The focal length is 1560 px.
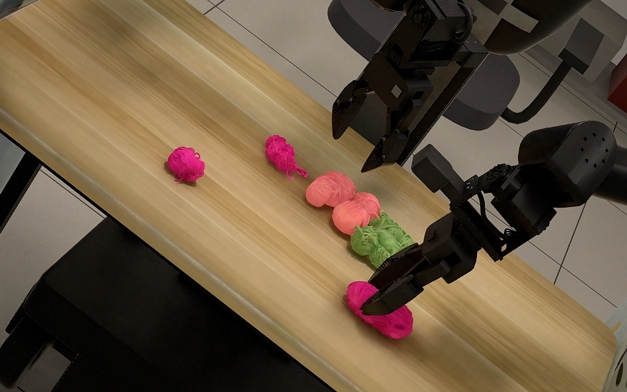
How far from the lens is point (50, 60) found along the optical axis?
2145 mm

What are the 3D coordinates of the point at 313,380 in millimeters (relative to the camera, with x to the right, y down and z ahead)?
(1, 325, 2747)

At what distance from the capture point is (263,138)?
231.3 cm

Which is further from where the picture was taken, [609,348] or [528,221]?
[609,348]

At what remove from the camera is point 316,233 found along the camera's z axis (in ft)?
7.187

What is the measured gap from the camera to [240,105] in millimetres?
2350

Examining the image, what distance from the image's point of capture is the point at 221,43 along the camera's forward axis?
2.470 meters

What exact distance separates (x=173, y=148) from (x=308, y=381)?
0.729m

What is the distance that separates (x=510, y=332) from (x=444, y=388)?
0.822ft

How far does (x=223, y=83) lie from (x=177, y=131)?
20.8 centimetres

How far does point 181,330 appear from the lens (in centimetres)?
264.3

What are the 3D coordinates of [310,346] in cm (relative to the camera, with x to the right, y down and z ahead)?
(-0.3, 19.0, 197.2)

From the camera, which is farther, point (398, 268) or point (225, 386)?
point (225, 386)

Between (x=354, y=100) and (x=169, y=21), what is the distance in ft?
1.250

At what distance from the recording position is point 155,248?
78.05 inches

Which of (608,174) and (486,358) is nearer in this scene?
(608,174)

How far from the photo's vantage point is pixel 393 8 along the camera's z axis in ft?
6.990
